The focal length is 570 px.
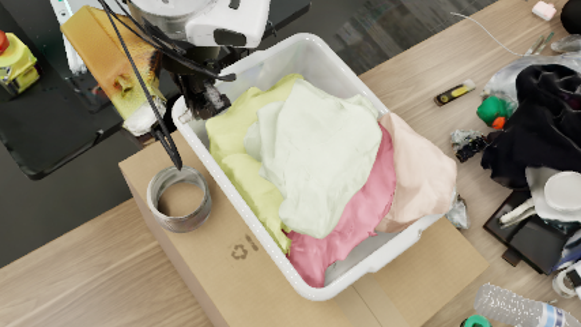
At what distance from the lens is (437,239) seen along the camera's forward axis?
0.849 m

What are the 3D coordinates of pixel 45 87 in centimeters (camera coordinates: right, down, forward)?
(-43.2, -13.2, 99.1)

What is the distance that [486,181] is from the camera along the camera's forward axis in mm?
1194

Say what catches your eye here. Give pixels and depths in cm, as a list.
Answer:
- peach cloth [411, 195]: 76.6 cm
- white plastic bin [377, 254]: 72.9 cm

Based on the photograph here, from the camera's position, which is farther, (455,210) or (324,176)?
(455,210)

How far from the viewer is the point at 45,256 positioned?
1072mm

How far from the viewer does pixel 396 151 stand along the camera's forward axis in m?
0.787

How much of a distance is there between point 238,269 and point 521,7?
1.044m

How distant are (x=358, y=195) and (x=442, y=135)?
0.548m

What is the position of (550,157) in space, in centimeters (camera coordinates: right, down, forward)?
(49.7, -1.1, 109.9)

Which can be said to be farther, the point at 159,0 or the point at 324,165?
the point at 324,165

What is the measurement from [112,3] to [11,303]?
1.871 ft

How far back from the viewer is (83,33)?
1.757 ft

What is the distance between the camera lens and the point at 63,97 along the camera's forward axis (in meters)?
0.983

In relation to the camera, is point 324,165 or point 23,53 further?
point 23,53

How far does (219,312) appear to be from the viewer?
78.7cm

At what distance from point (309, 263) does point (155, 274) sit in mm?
420

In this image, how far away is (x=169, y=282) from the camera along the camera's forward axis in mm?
1062
